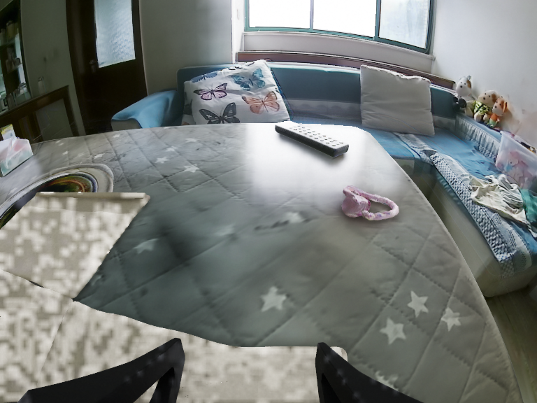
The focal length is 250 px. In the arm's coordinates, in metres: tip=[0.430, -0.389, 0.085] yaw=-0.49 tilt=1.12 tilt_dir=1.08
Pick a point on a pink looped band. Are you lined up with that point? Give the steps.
Pink looped band: at (363, 205)
Spot straight below the gripper: (253, 375)
Gap right in the picture ≈ 0.113 m
Gap up in the picture ≈ 0.167 m
Picture right, in the arm's axes = (cos(yaw), sin(yaw)) = (cos(-0.49), sin(-0.49)) = (0.882, -0.471)
Picture up, in the arm's axes = (-sin(yaw), cos(yaw)) = (0.471, 0.882)
Move = gap right × picture right + gap up × picture up = 0.113 × (0.882, -0.471) + 0.167 × (0.471, 0.882) = (0.178, 0.094) m
Target = tip + move = (0.430, -0.389) + (0.178, 0.094) = (0.608, -0.295) m
Distance to move = √(0.178² + 0.094²) = 0.201 m
Lined up (within 0.02 m)? 0.201 ≥ 0.02, so no
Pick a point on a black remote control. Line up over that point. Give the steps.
Black remote control: at (308, 140)
Spot straight below the gripper: (253, 375)
Gap right in the picture ≈ 0.076 m
Gap up in the picture ≈ 0.349 m
Picture right, in the arm's axes = (cos(yaw), sin(yaw)) = (cos(-0.49), sin(-0.49)) = (0.882, -0.471)
Picture up, in the arm's axes = (-sin(yaw), cos(yaw)) = (0.471, 0.882)
Move = gap right × picture right + gap up × picture up = 0.076 × (0.882, -0.471) + 0.349 × (0.471, 0.882) = (0.231, 0.272) m
Target = tip + move = (0.430, -0.389) + (0.231, 0.272) = (0.661, -0.117) m
Distance to move = √(0.231² + 0.272²) = 0.357 m
Lined up to begin with (within 0.02 m)? 0.357 ≥ 0.02, so no
